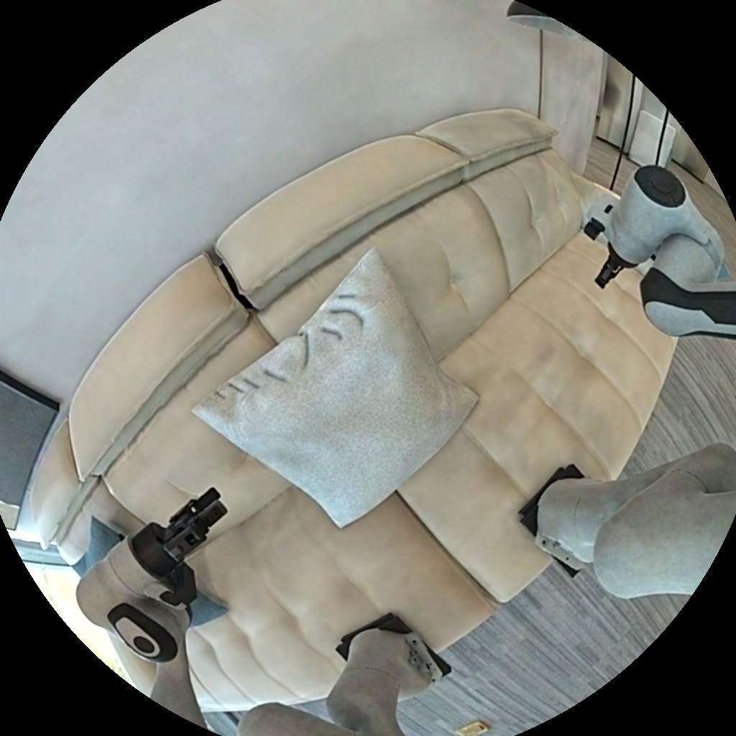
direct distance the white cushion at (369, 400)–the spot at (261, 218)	15.3 in
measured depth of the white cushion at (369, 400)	15.9 in
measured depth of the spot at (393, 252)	20.3 in
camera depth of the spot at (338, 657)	15.2 in
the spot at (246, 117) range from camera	13.3 in
